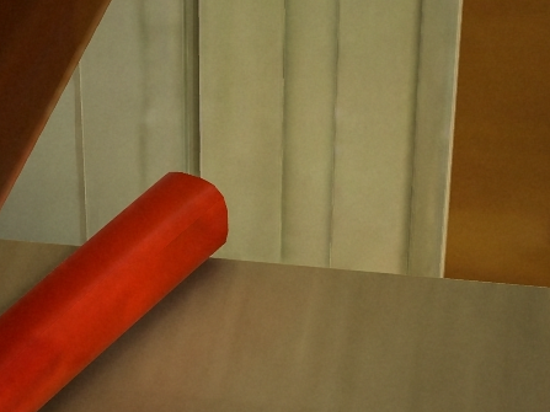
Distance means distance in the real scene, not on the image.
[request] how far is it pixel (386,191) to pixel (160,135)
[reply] 0.20 metres
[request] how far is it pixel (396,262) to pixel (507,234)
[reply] 0.28 metres
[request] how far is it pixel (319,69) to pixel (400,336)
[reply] 1.31 metres
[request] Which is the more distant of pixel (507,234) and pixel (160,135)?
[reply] pixel (507,234)
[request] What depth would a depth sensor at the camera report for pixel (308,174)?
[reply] 1.78 metres
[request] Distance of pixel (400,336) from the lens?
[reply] 0.42 metres
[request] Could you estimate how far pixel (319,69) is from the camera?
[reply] 1.72 metres
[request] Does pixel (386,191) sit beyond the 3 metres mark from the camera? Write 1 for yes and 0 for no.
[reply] 0
